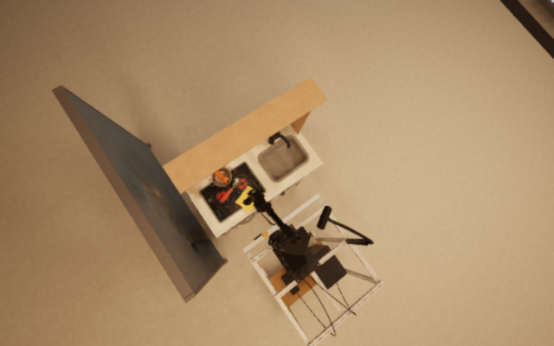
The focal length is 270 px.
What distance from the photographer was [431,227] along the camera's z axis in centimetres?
215.5

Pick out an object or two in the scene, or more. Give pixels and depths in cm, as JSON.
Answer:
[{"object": "pot", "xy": [223, 170], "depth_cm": 136.5}]

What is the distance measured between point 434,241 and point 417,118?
3.369ft

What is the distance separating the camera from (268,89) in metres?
2.257

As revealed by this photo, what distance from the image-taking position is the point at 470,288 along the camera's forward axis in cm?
208.4

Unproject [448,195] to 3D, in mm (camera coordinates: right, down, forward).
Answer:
(1402, 180, 2234)

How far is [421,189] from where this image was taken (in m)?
2.218

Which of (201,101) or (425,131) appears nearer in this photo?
(201,101)

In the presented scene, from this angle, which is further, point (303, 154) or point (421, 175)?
point (421, 175)

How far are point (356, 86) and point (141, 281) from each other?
223.4 cm

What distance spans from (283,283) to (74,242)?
143.6cm

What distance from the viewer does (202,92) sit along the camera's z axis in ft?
7.164

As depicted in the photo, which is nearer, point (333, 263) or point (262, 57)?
point (333, 263)

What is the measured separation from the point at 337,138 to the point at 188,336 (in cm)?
177.7

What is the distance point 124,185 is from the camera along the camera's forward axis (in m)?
1.091

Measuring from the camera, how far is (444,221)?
7.149ft

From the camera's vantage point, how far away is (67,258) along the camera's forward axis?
1.816 meters

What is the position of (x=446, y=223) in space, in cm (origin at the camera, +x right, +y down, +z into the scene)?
(134.6, 40.3, 217.7)
